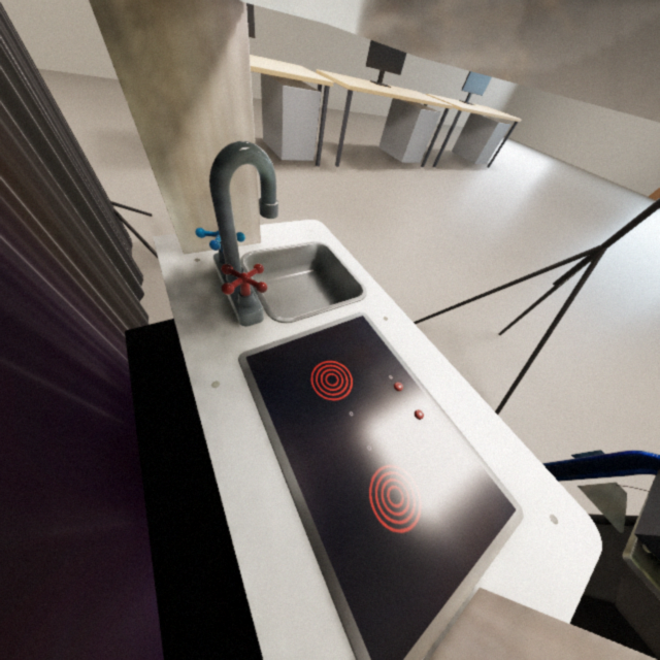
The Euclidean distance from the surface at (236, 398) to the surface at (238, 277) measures 13.2 centimetres.
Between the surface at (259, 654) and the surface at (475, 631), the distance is 44.1 centimetres.
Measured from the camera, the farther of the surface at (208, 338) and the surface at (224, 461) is the surface at (208, 338).
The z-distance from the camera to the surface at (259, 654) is 36.7 centimetres.
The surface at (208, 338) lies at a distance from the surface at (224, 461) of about 13.7 centimetres.
